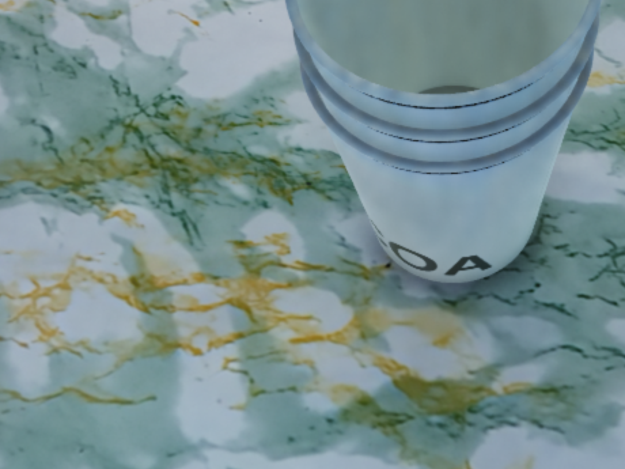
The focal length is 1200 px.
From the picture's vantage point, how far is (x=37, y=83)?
0.509 m

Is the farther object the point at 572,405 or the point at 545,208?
the point at 545,208

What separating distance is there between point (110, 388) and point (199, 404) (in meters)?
0.034

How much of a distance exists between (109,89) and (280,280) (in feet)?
0.388

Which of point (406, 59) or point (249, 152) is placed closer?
point (406, 59)

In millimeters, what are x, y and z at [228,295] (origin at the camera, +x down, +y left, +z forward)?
(23, 31, 452)

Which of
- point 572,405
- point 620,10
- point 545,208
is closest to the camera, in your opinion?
point 572,405

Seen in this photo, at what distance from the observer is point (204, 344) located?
444mm

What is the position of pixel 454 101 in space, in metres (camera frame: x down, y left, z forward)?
(-0.035, -0.037, 0.310)

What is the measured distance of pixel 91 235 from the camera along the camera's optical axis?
1.547 feet

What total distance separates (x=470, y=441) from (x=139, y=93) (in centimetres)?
20.1

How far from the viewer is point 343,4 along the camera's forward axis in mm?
374

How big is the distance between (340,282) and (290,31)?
4.68 inches

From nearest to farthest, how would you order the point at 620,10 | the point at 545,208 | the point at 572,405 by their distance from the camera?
1. the point at 572,405
2. the point at 545,208
3. the point at 620,10

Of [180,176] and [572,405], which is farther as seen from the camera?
[180,176]

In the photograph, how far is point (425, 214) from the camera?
378mm

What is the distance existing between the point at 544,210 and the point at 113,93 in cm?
18.5

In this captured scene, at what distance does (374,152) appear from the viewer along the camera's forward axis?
1.133 feet

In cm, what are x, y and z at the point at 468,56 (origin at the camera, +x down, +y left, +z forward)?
(-6.2, -5.4, 41.7)

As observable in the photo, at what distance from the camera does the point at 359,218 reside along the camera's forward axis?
460 mm

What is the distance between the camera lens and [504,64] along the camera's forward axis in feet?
1.349

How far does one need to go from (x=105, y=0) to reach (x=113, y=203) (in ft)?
0.335

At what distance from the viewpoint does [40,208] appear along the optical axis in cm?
48.0
